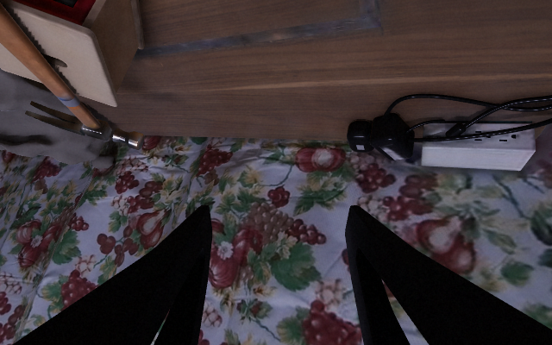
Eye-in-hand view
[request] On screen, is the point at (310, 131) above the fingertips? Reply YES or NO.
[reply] YES
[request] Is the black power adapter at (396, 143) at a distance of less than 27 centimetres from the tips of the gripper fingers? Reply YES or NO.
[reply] NO
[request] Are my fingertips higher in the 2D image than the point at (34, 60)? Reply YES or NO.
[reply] NO
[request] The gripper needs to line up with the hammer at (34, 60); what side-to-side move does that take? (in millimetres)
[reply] Left by 253 millimetres
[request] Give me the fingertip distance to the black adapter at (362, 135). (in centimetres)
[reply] 43.7 centimetres
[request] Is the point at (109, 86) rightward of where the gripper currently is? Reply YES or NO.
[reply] NO
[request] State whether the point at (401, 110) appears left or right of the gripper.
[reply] Right
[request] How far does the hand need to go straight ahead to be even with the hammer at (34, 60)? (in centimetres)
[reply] 27.0 centimetres
